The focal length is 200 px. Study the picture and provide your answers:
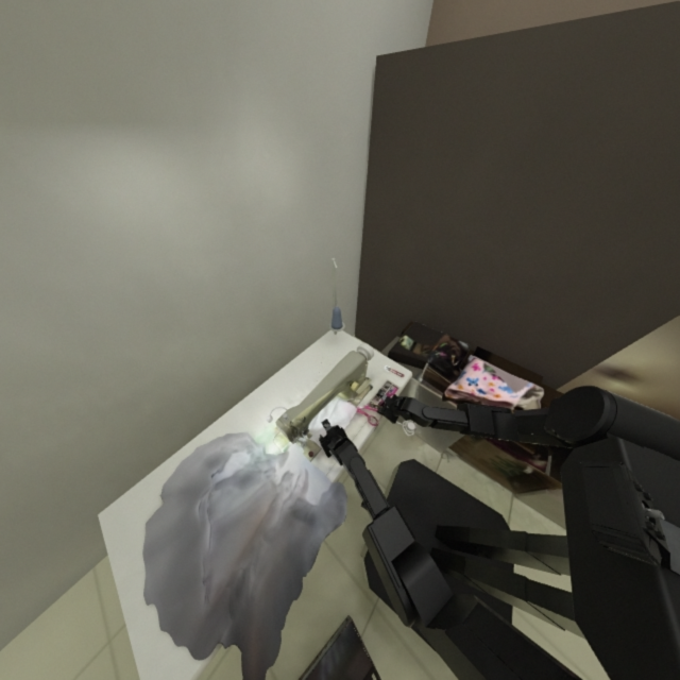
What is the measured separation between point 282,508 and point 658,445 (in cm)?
86.6

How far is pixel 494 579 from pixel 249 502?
0.77 metres

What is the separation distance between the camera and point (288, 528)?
2.035 feet

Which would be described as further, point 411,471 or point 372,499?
point 411,471

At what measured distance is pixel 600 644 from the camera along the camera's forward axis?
8.95 inches

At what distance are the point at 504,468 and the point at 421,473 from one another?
544mm

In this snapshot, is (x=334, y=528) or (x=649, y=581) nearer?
(x=649, y=581)

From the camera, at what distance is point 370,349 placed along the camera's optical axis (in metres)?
0.88

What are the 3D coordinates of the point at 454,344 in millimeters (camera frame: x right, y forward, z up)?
(736, 1270, -31)

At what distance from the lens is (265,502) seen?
66.3 cm

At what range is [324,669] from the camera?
2.880 ft

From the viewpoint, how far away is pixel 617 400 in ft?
1.13

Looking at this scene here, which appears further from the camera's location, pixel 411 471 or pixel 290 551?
pixel 411 471

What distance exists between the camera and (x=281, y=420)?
25.94 inches

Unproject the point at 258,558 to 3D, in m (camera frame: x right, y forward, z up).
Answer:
(-0.238, 0.576, -0.638)

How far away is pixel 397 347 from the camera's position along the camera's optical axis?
1273 mm

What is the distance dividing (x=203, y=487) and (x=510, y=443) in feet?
5.27
